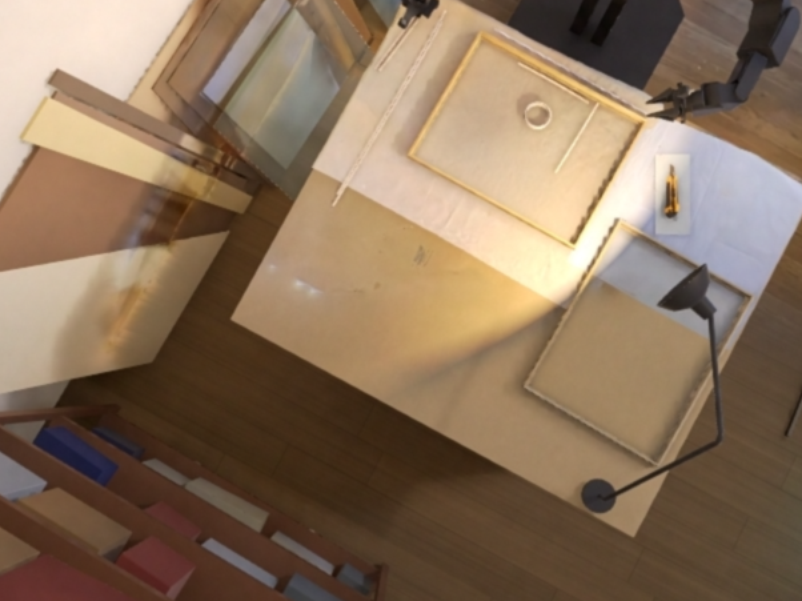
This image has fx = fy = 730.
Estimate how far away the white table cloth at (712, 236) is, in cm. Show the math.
Actual size ≈ 54.8 cm
Edges: (614, 182), (772, 269)
Size in pixels = sqrt((772 - 614)^2 + (269 - 182)^2) = 180 px
Depth = focal length * actual size / size in pixels = 730 * 54.8 / 180 = 222.2 cm
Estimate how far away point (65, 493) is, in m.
2.101
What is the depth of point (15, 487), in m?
1.967
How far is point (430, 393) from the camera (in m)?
2.227
